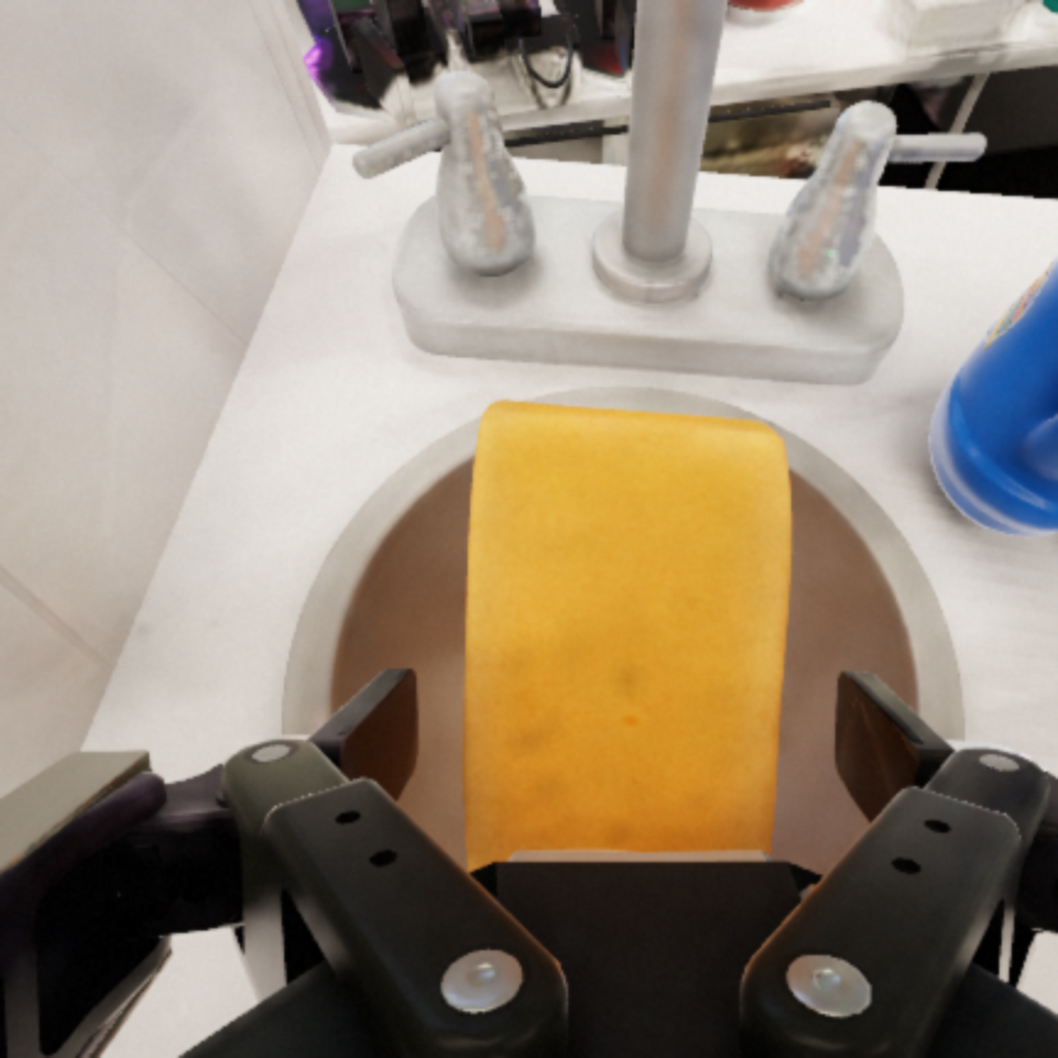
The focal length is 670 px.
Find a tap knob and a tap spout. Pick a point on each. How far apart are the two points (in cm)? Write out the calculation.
Tap knob: at (481, 219), depth ≈ 18.2 cm
Tap spout: at (669, 155), depth ≈ 16.6 cm
Gap across the image ≈ 5.1 cm
Depth gap = 18.2 − 16.6 = 1.6 cm
Distance = √(gap across the image² + depth gap²) = √(5.1² + 1.6²) = 5.3 cm
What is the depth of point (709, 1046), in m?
0.05
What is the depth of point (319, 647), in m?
0.16
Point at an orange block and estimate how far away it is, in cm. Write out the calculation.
Location: (618, 701)
Opposite edges: (465, 634), (785, 645)
Span in the image = √((785 − 465)² + (645 − 634)²) = 320 px
Real span ≈ 5.5 cm
Depth = focal length × real span / span in the image = 670 × 5.5 / 320 = 11.5 cm
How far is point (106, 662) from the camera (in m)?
0.16
